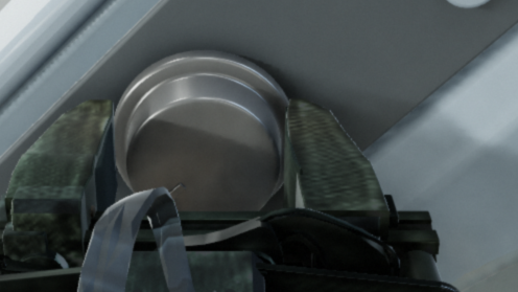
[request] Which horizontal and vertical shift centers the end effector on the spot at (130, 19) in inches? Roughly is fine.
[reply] left: 1 inch, up: 1 inch
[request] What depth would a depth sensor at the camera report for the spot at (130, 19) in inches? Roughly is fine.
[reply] approximately 9 inches
